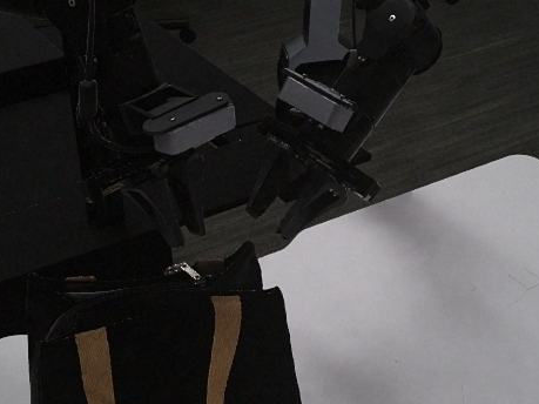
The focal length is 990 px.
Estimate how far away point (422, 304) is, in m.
1.185
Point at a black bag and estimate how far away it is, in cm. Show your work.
Position in the image: (119, 399)
Edges: (30, 395), (293, 357)
Span in pixels = √((293 − 30)² + (395 − 357)²) = 266 px
Real span ≈ 23.8 cm
Distance from the camera = focal length × real span / span in pixels = 990 × 23.8 / 266 = 88.6 cm
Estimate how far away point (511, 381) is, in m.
1.074
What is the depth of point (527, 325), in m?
1.149
